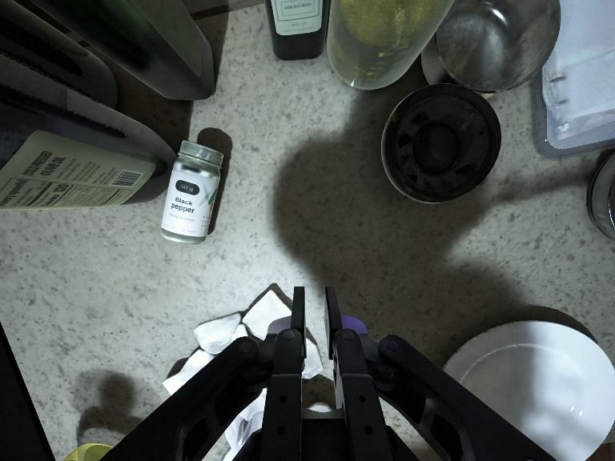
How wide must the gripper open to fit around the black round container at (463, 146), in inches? I'd put it at 4.1 in.
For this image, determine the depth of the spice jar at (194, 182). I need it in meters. Somewhere near 0.223 m.
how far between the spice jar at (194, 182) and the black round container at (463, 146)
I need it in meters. It comes to 0.255 m.
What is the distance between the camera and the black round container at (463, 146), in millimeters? I'd estimate 207 mm.
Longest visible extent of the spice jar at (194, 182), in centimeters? It's 8.5 cm long.
